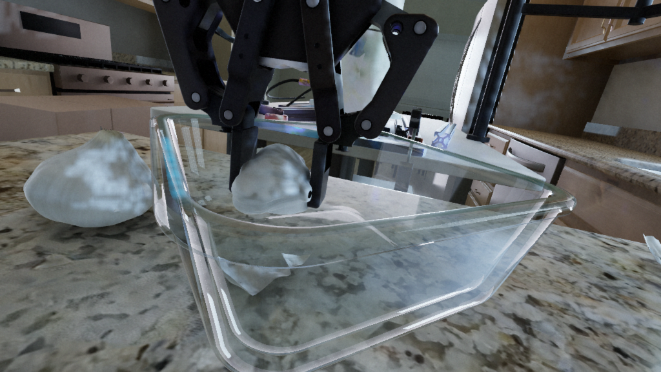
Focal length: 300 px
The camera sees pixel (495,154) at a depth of 617 millimetres.
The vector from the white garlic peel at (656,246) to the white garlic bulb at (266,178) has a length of 283 millimetres.
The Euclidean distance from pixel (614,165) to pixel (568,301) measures 912 millimetres.
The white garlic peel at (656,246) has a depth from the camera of 218 millimetres.
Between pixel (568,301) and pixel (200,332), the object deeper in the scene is pixel (568,301).
